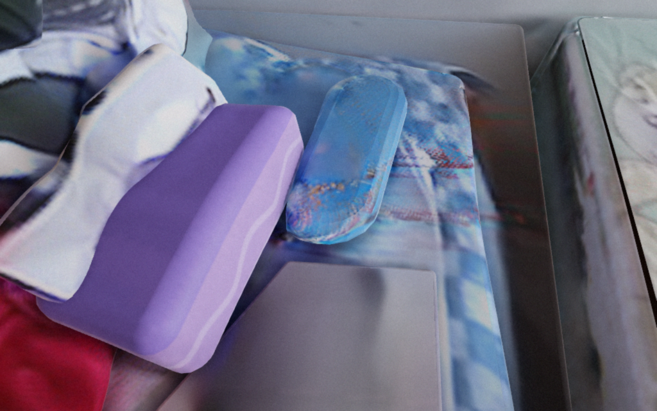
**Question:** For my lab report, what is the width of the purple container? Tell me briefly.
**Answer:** 0.074 m or so.

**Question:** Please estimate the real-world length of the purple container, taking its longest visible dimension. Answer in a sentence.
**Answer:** I'd guess 0.134 m.

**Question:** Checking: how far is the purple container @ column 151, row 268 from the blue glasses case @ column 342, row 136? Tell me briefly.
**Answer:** Just about 0.143 m.

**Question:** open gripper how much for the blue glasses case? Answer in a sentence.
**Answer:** I'd say 0.059 m.

